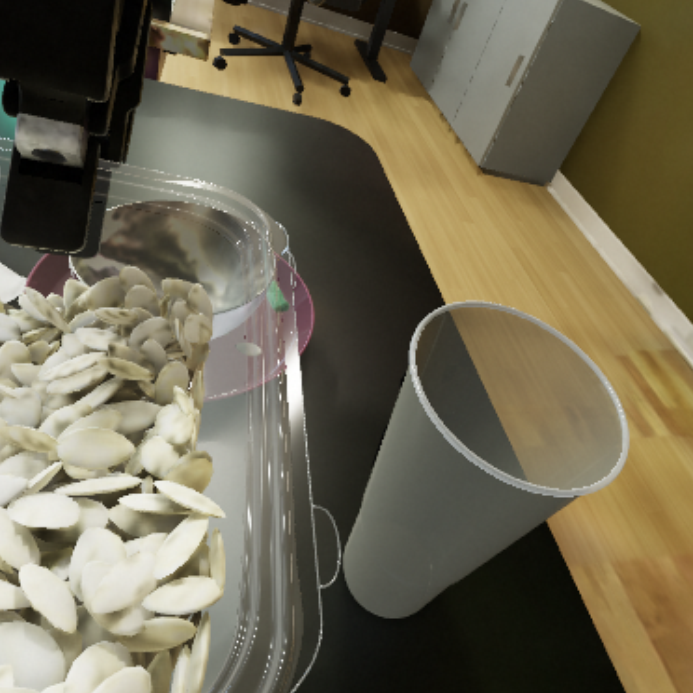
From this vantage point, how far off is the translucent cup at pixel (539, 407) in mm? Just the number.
270
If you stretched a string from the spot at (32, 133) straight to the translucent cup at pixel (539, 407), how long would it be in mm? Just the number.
233
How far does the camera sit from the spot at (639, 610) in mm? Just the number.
1159
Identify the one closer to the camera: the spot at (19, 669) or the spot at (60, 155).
spot at (19, 669)
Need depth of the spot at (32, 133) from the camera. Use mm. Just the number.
173
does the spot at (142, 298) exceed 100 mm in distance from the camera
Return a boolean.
True
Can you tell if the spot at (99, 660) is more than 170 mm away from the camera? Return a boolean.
False
